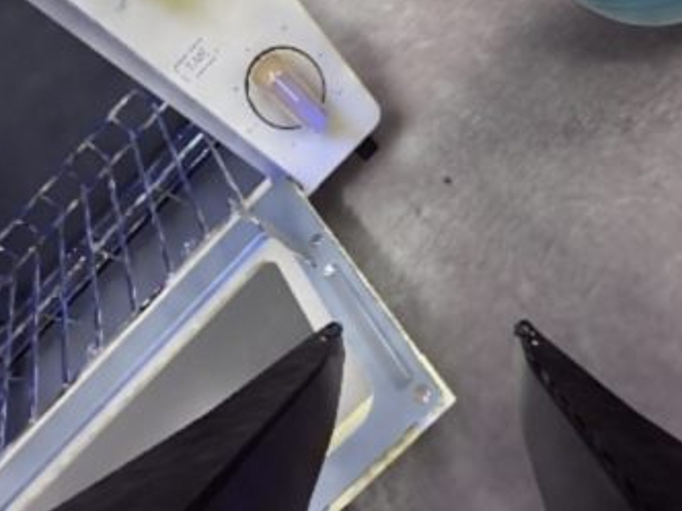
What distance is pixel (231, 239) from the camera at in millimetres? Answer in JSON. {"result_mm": 245}
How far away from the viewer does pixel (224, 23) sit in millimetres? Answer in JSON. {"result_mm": 189}
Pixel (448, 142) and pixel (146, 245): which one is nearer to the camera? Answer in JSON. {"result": "pixel (448, 142)"}
